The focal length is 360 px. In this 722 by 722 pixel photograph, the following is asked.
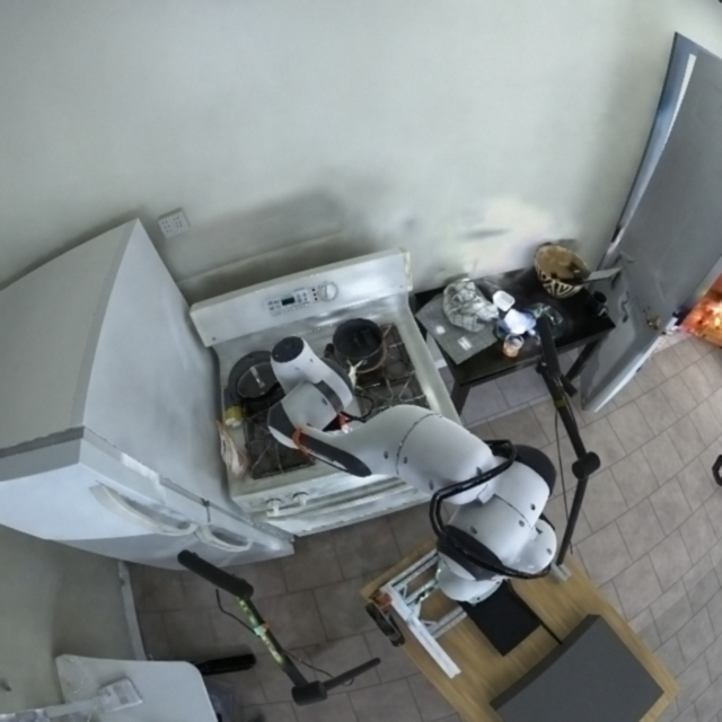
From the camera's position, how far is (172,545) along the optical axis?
1.021m

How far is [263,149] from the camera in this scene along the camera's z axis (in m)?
0.941

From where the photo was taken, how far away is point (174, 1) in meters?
0.492

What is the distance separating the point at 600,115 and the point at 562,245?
75.1 centimetres

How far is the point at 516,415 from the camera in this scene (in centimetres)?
204.8

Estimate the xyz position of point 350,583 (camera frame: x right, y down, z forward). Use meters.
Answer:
(-0.055, 1.137, 1.610)

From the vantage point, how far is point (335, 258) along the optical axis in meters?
1.380

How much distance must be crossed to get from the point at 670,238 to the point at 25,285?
2523mm

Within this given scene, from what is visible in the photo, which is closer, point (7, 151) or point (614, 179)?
point (7, 151)

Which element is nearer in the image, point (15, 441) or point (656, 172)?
point (15, 441)

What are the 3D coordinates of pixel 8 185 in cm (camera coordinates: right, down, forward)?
(-111.2, -55.3, 65.3)

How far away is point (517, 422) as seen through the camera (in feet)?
6.635

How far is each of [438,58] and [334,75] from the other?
0.328 meters

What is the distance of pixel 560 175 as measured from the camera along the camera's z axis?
4.206ft

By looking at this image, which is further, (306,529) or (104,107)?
(306,529)

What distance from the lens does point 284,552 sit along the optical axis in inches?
60.23

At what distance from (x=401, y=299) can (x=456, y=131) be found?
0.656 m
